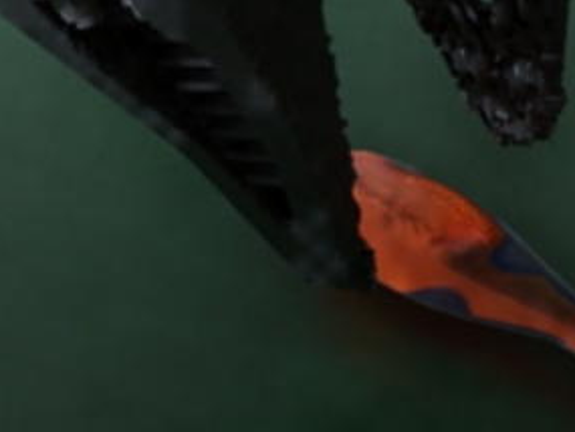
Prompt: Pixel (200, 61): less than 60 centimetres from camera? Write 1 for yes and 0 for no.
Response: 1

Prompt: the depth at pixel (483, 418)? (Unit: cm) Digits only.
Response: 26.1

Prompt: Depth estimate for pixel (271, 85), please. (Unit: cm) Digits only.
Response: 22.3

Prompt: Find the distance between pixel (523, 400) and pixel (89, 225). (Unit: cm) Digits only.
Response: 10.3

